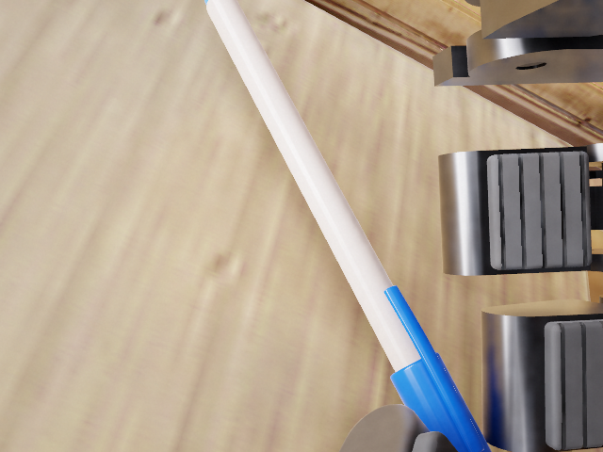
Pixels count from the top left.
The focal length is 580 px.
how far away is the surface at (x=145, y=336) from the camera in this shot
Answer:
11.3 centimetres
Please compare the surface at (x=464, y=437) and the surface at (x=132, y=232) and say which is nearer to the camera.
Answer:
the surface at (x=464, y=437)
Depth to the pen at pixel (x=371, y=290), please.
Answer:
10.7 centimetres
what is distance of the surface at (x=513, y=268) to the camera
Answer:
10.3 centimetres
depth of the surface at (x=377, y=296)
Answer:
10.7 centimetres
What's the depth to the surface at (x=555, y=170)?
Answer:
10.3 centimetres
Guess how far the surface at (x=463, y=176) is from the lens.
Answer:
10.6 centimetres
